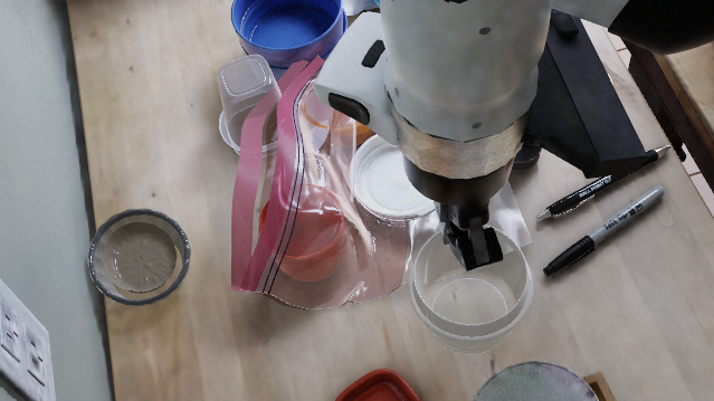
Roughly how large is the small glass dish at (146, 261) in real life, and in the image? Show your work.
Real span ≈ 9.0 cm
Edges: (87, 257), (189, 257)
Span in the image = 189 − 87 = 102 px
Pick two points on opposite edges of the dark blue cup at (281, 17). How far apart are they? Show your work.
Real span ≈ 10.9 cm
Edges: (232, 22), (342, 11)
Span in the image = √((342 − 232)² + (22 − 11)²) = 111 px
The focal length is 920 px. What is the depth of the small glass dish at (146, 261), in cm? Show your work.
Distance from the camera = focal length × real span / span in the image = 920 × 9.0 / 102 = 81.2 cm
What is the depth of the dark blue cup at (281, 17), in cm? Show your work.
Distance from the camera = focal length × real span / span in the image = 920 × 10.9 / 111 = 90.3 cm
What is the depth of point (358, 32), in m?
0.573
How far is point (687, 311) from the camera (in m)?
0.763
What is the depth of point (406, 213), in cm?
81.0
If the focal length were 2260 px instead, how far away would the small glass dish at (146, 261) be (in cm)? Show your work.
Distance from the camera = focal length × real span / span in the image = 2260 × 9.0 / 102 = 199.4 cm
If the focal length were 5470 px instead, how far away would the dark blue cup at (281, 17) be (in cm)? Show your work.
Distance from the camera = focal length × real span / span in the image = 5470 × 10.9 / 111 = 537.1 cm
